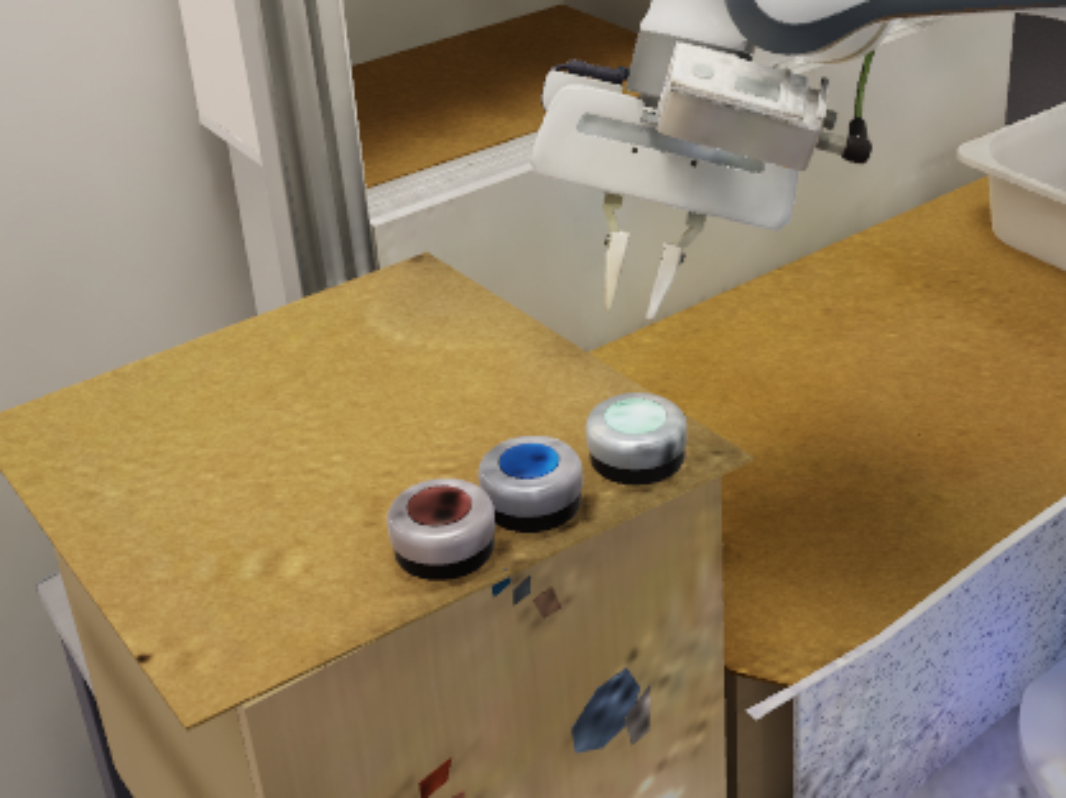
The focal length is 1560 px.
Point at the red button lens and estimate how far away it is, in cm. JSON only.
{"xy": [427, 513], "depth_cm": 104.2}
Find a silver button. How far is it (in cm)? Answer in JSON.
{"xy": [518, 511], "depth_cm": 106.5}
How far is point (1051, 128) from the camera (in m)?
1.866
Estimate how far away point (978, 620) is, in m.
1.348
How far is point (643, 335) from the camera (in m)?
1.690
